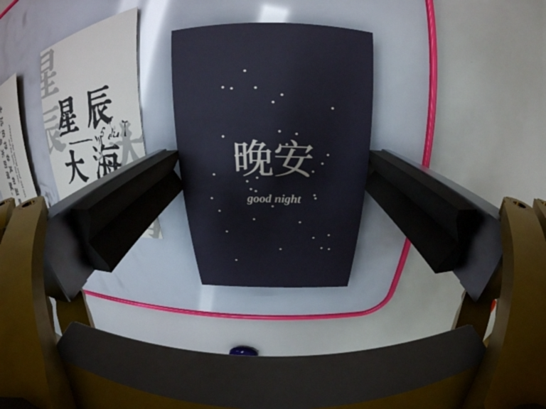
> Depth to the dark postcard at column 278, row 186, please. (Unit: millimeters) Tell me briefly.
115 mm.
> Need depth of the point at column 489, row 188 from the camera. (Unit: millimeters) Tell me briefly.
Somewhere near 129 mm.
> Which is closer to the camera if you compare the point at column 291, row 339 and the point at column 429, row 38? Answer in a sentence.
I'd say the point at column 429, row 38.
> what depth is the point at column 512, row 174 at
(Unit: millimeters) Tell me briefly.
Somewhere near 122 mm.
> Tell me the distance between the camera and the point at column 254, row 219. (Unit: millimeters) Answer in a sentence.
It's about 122 mm away.
